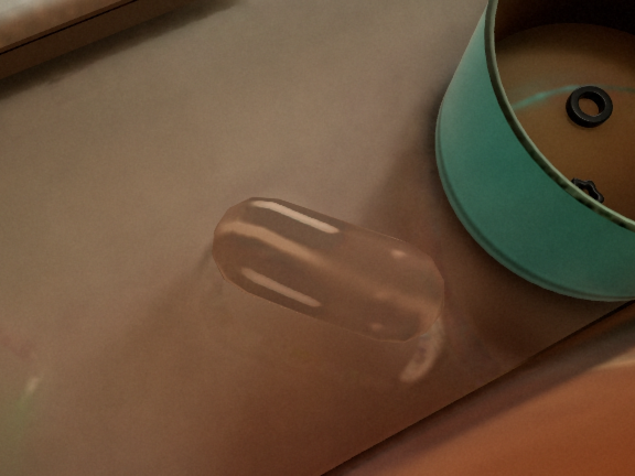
**Distance from camera to point x=621, y=26: does it exceed 0.3 m?**
no

**Along the viewing direction, how far away is point x=607, y=149 in m?**
0.154 m

**Checking: how far is point x=584, y=84 from my camera right now in m?**
0.160 m

**Nearer to camera: point x=544, y=18, or point x=492, y=158?**
point x=492, y=158

**So how far away from us is point x=58, y=51 in this picture in m?**
0.152 m

**Please tell me the depth of point x=56, y=54 as seen from the camera. (Unit: m)**
0.153 m

**Let me check the distance from point x=58, y=51 to point x=607, y=149. (Unit: m)**
0.144 m

